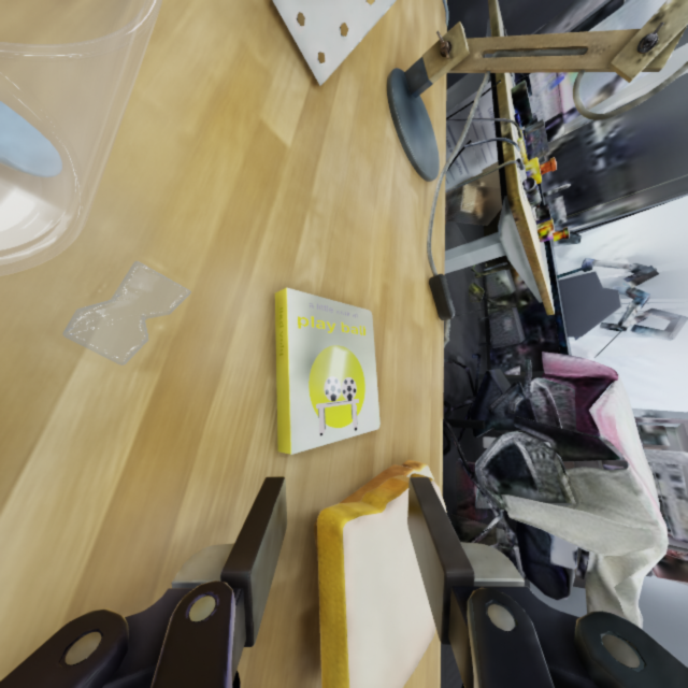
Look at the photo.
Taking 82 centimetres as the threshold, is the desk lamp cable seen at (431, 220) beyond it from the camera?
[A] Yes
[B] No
[B] No
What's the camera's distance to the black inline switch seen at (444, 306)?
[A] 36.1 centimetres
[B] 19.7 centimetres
[A] 36.1 centimetres
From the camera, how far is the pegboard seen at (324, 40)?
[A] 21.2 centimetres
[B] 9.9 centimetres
[A] 21.2 centimetres
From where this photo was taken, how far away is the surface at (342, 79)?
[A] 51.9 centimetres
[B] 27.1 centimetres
[B] 27.1 centimetres
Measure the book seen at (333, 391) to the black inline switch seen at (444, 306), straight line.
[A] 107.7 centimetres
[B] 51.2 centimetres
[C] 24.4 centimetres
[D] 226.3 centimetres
[C] 24.4 centimetres
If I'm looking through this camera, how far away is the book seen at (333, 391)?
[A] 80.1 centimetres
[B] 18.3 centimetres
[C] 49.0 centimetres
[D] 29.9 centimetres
[B] 18.3 centimetres
